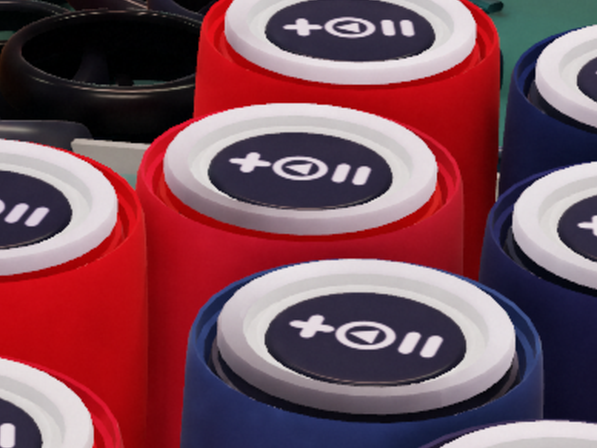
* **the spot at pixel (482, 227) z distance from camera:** 41.6 inches.
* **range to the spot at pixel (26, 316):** 35.8 inches.
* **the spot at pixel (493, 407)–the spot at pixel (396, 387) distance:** 0.9 inches.
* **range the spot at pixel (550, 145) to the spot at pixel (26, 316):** 6.6 inches.
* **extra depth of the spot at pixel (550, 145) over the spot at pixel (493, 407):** 5.6 inches.
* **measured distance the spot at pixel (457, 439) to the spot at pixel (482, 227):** 8.8 inches.
